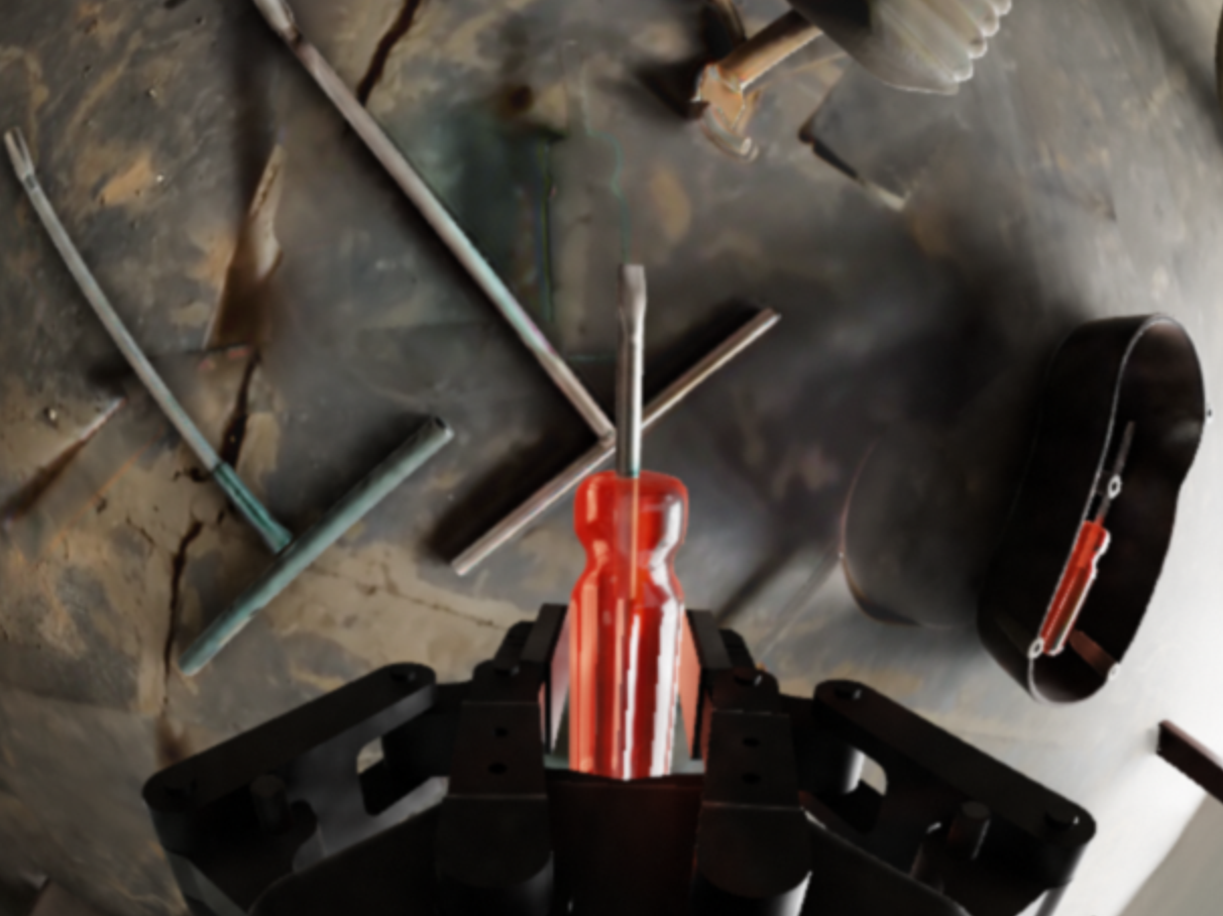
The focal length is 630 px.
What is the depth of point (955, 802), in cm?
7.4
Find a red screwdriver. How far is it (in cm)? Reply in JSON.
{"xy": [626, 535], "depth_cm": 13.7}
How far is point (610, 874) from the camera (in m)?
0.062
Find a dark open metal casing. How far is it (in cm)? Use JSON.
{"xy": [1119, 356], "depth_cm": 25.6}
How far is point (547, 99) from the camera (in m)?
0.244
